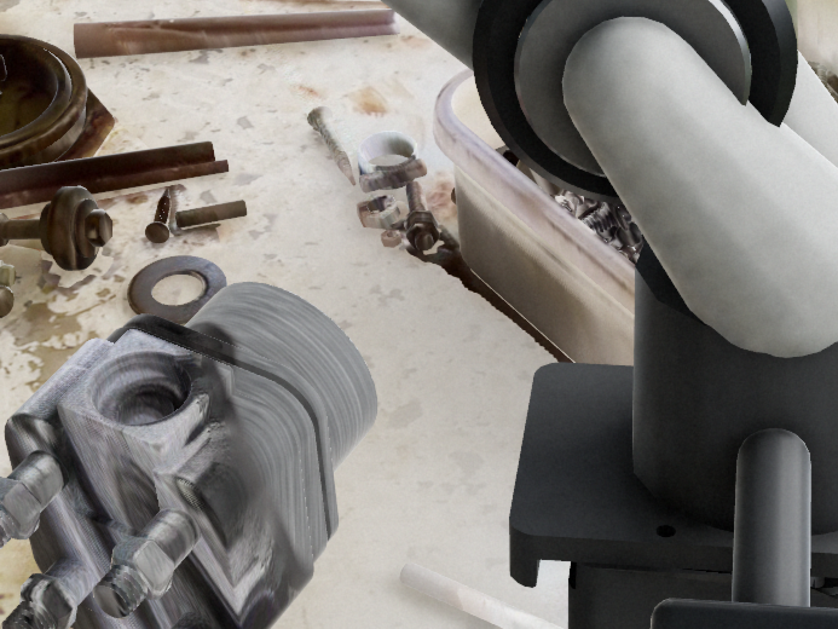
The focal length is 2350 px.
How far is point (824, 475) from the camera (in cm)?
45.1
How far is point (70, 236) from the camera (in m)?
0.689
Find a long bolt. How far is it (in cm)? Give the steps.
Pixel: (74, 225)
Edges: (56, 192), (56, 262)
Size in pixels = 262 - 192 = 70 px
Physical size ~ 2.1 cm
Depth = focal length * physical size / size in pixels = 2350 * 2.1 / 70 = 70.5 cm
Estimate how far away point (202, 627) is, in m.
0.543
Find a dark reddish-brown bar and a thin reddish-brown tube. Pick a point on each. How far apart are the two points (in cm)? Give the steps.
Dark reddish-brown bar: pixel (119, 172), depth ~ 72.5 cm
Thin reddish-brown tube: pixel (125, 39), depth ~ 77.6 cm
Difference across the image ~ 4.7 cm
Depth difference = 77.6 - 72.5 = 5.1 cm
Distance = sqrt(difference across the image**2 + depth difference**2) = sqrt(4.7**2 + 5.1**2) = 6.9 cm
